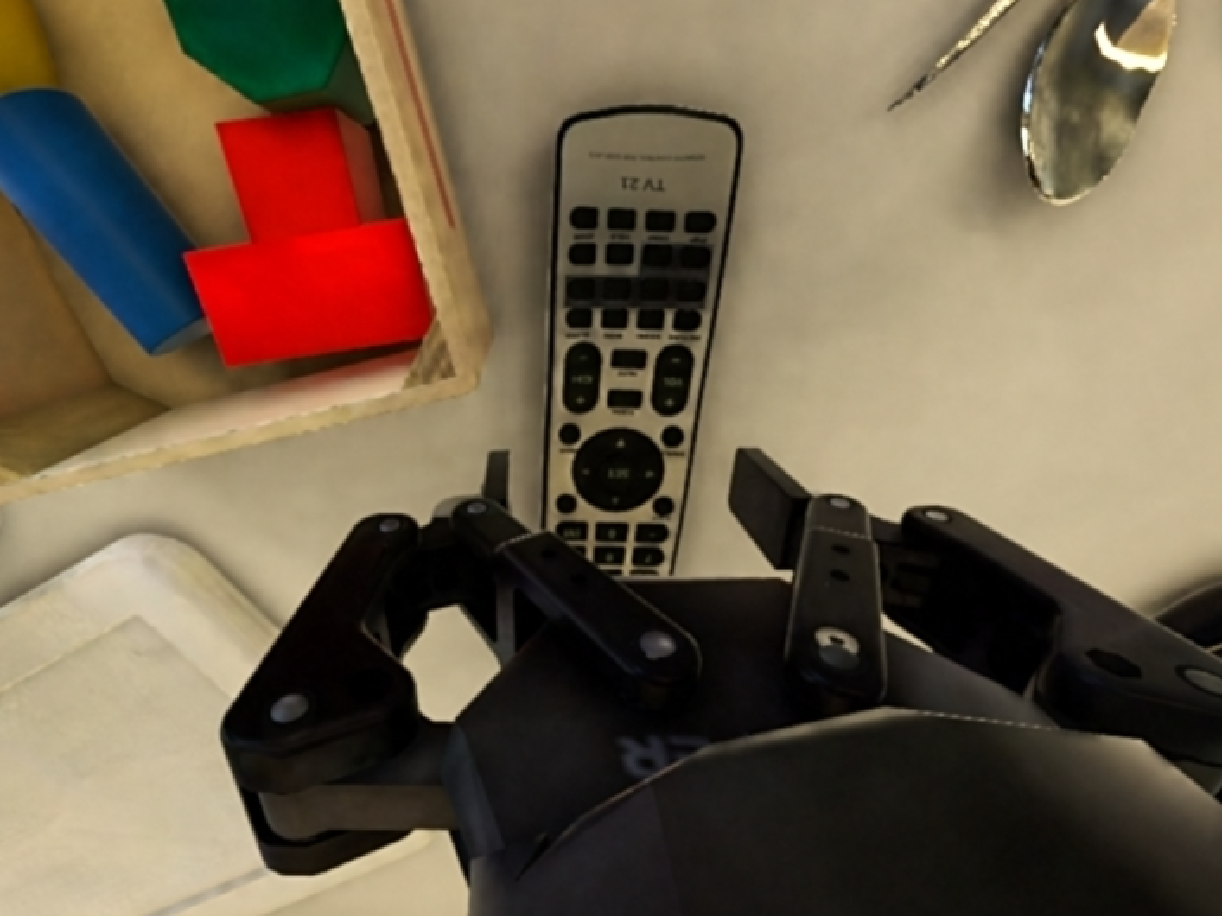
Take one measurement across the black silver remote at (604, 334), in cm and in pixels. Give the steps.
Real size: about 4.9 cm
Edge pixels: (546, 326), (710, 349)
Size in the image = sqrt((710 - 546)^2 + (349 - 326)^2) = 166 px
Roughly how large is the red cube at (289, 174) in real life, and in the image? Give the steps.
Real size: about 3.8 cm
Edge pixels: (231, 183), (375, 161)
Size in the image = sqrt((375 - 231)^2 + (183 - 161)^2) = 146 px
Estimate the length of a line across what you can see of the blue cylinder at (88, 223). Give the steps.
Real size: about 2.9 cm
Edge pixels: (57, 252), (142, 176)
Size in the image = sqrt((142 - 57)^2 + (252 - 176)^2) = 114 px
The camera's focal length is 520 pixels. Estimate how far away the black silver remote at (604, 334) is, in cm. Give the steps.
Depth = focal length * real size / size in the image = 520 * 4.9 / 166 = 15.3 cm
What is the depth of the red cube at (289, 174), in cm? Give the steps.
Depth = focal length * real size / size in the image = 520 * 3.8 / 146 = 13.5 cm
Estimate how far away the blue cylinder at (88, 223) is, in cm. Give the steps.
Depth = focal length * real size / size in the image = 520 * 2.9 / 114 = 13.2 cm
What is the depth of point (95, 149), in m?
0.131
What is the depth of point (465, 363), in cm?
11.5
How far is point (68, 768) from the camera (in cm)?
24.0
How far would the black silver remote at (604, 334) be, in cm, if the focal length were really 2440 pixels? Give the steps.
Depth = focal length * real size / size in the image = 2440 * 4.9 / 166 = 72.0 cm
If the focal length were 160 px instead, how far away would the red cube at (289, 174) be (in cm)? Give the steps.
Depth = focal length * real size / size in the image = 160 * 3.8 / 146 = 4.2 cm
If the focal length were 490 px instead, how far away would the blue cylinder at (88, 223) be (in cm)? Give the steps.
Depth = focal length * real size / size in the image = 490 * 2.9 / 114 = 12.5 cm
